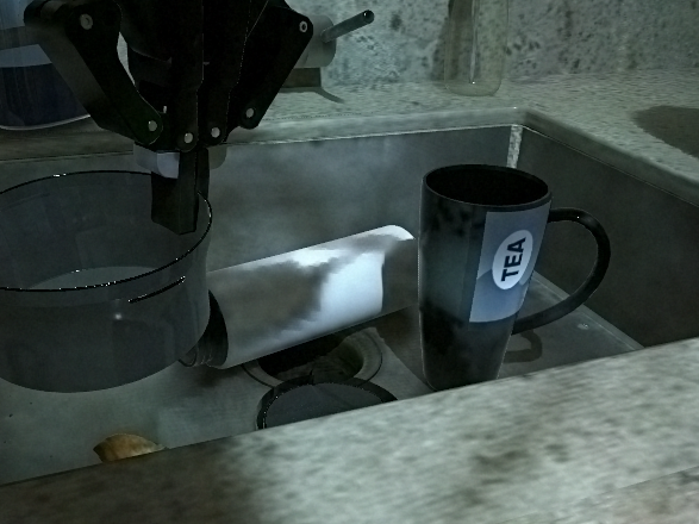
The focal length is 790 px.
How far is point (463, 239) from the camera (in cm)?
51.9
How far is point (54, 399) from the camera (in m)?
0.560
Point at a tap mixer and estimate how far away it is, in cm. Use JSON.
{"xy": [322, 50], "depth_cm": 73.2}
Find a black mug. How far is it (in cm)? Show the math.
Pixel: (488, 210)
Endpoints: (417, 277), (603, 277)
Size in pixels = 603 − 417 = 186 px
Real size ≈ 12.7 cm
Distance from the camera = focal length × real size / size in pixels = 790 × 12.7 / 186 = 53.9 cm
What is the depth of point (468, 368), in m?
0.566
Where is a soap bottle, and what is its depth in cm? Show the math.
Pixel: (473, 22)
Endpoints: (448, 24), (508, 29)
Size in pixels = √((508 − 448)² + (29 − 24)²) = 60 px
Real size ≈ 5.8 cm
Distance from the camera = focal length × real size / size in pixels = 790 × 5.8 / 60 = 76.4 cm
